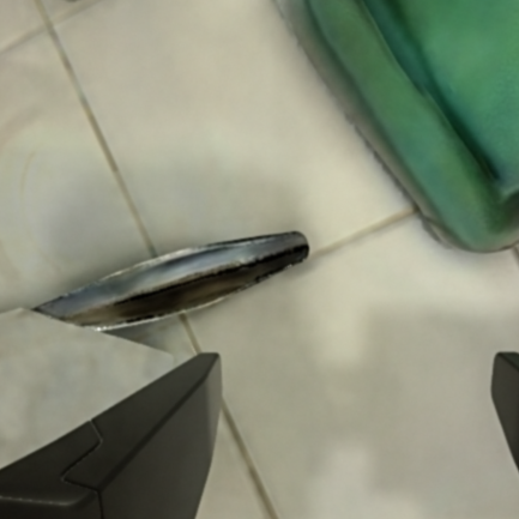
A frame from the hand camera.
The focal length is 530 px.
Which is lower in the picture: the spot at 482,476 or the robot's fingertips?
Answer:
the spot at 482,476
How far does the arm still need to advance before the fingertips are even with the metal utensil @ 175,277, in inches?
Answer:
about 2.6 in
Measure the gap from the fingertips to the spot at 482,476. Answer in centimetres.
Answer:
about 9.1 cm
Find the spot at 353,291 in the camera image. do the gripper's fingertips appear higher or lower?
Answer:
lower
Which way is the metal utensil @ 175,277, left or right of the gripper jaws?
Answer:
left
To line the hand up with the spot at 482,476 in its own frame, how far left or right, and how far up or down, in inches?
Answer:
1.8 in to the right and 2.5 in down
